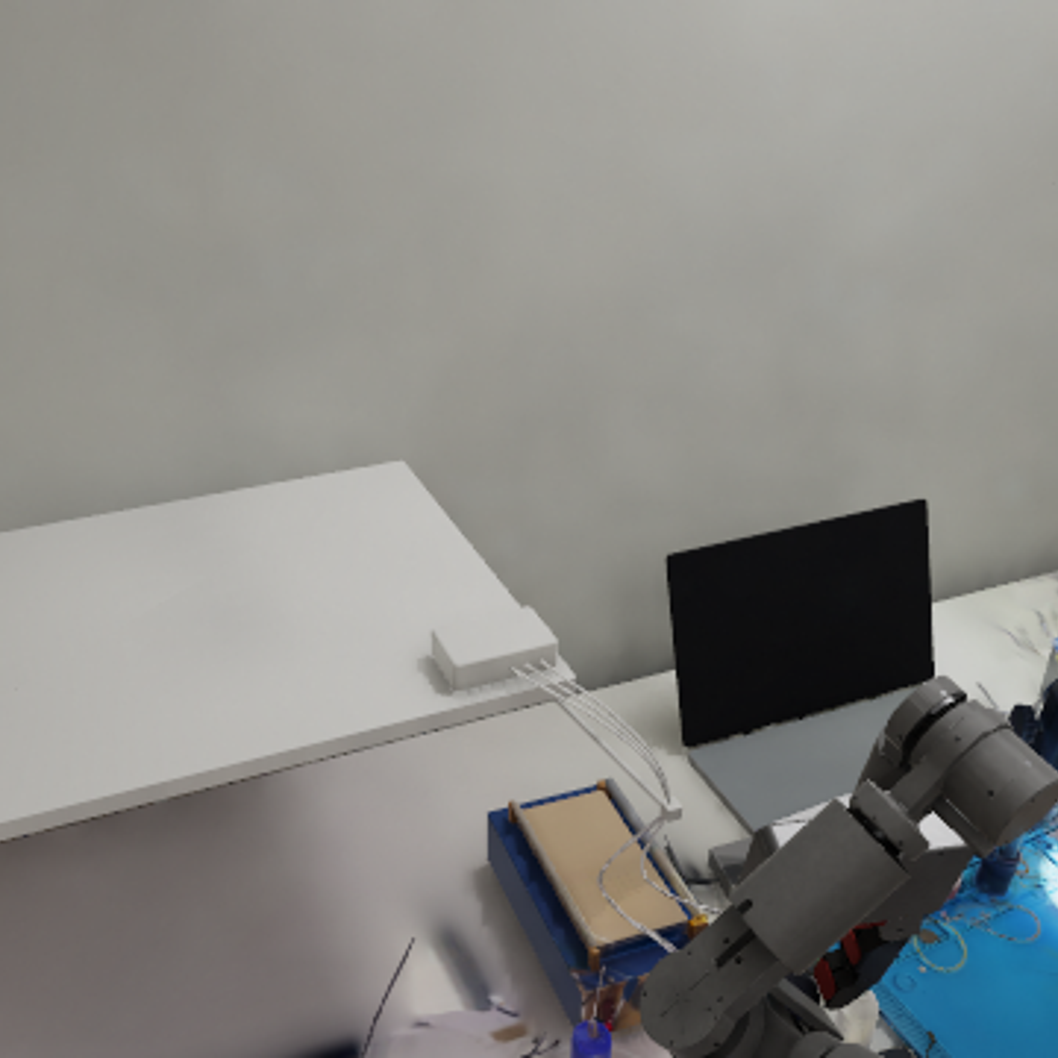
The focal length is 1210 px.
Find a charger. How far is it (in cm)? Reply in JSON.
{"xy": [521, 633], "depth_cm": 119.0}
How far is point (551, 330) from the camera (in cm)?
159.6
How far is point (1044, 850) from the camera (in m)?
1.55
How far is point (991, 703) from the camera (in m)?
1.84
